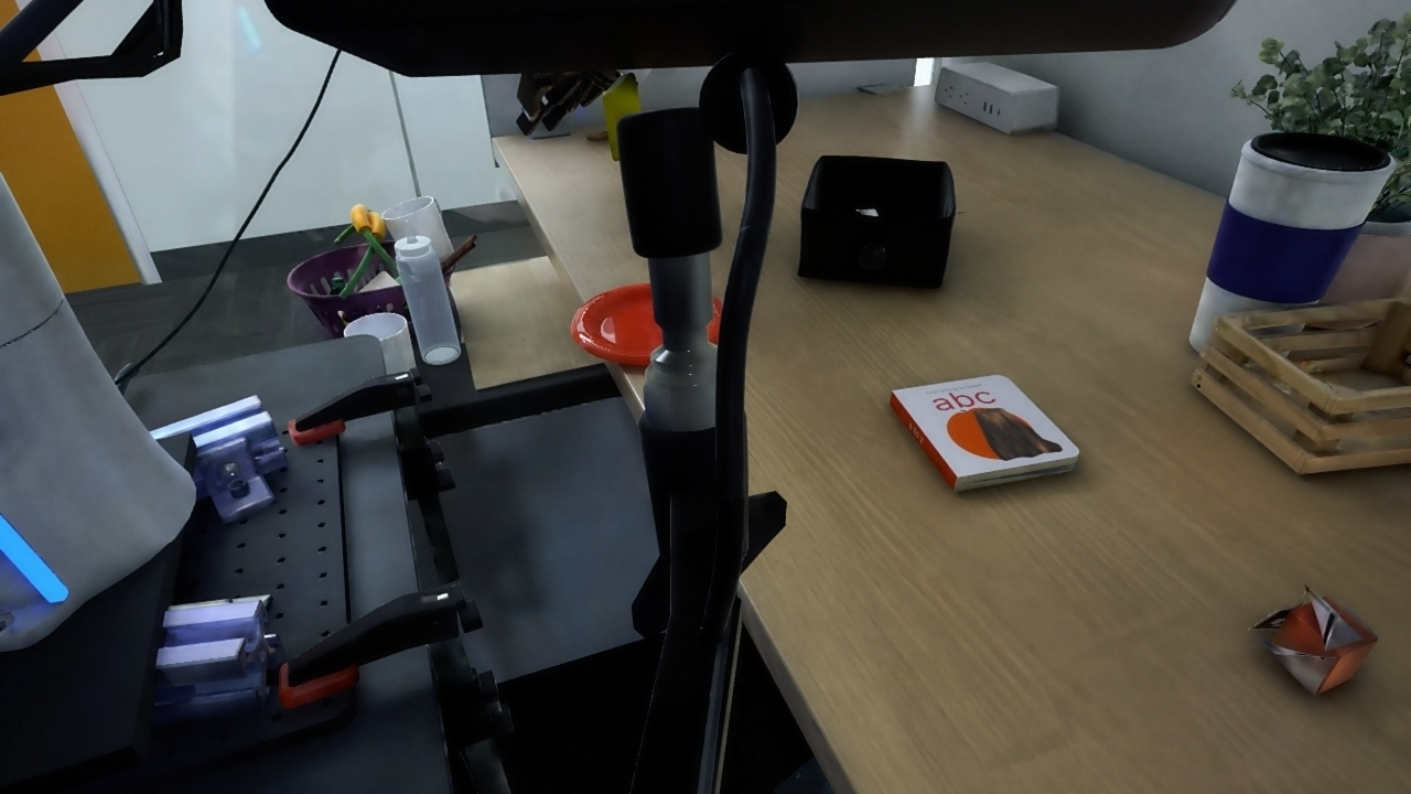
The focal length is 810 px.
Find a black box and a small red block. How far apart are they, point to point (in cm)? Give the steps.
Black box: at (844, 254), depth: about 74.5 cm
Small red block: at (1331, 652), depth: about 38.0 cm
Gap in the image plane: about 29.9 cm
Depth gap = 74.5 - 38.0 = 36.5 cm
Straight-line distance = sqrt(gap in the image plane^2 + depth gap^2) = sqrt(29.9^2 + 36.5^2) = 47.2 cm
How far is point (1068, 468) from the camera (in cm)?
53.2
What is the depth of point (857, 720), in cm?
38.6
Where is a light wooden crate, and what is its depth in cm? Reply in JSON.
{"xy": [1356, 397], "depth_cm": 49.3}
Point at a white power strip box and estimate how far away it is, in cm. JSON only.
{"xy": [1022, 96], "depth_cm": 110.6}
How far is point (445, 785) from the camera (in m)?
0.42
